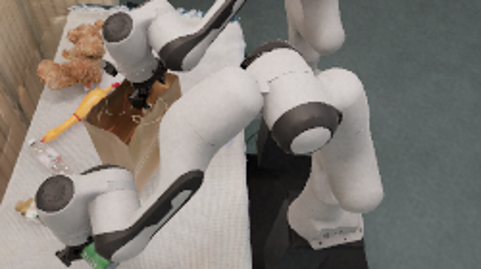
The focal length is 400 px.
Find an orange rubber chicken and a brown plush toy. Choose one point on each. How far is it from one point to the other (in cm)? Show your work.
Orange rubber chicken: at (95, 93), depth ≈ 136.1 cm
Brown plush toy: at (87, 45), depth ≈ 136.4 cm
Gap in the image plane ≈ 16.7 cm
Depth gap = 136.4 - 136.1 = 0.3 cm
Total distance = √(gap in the image plane² + depth gap²) = √(16.7² + 0.3²) = 16.7 cm
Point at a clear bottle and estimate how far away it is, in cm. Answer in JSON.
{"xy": [50, 162], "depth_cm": 120.4}
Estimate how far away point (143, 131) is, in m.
1.081
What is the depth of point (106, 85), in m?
1.469
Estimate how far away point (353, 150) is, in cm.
78.6
